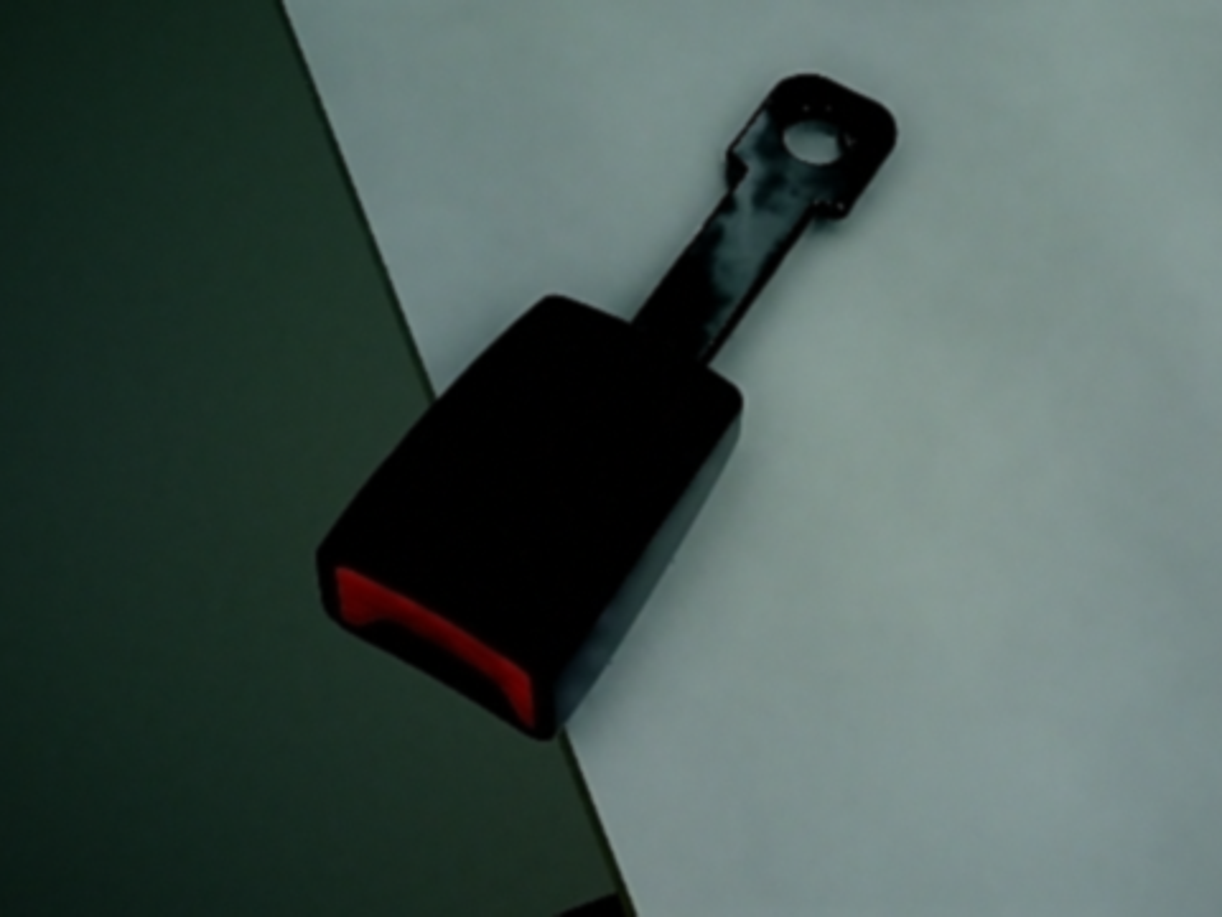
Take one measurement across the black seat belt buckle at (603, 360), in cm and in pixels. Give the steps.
Real size ~ 4.7 cm
Opposite edges: (525, 310), (735, 444)
Size in pixels = sqrt((735 - 525)**2 + (444 - 310)**2) = 249 px
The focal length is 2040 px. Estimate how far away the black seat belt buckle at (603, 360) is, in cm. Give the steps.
Distance = focal length * real size / size in pixels = 2040 * 4.7 / 249 = 38.5 cm
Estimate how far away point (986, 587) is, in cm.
38.8
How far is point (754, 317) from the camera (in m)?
0.415
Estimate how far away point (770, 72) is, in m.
0.443
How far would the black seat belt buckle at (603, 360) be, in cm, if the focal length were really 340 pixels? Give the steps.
Distance = focal length * real size / size in pixels = 340 * 4.7 / 249 = 6.4 cm
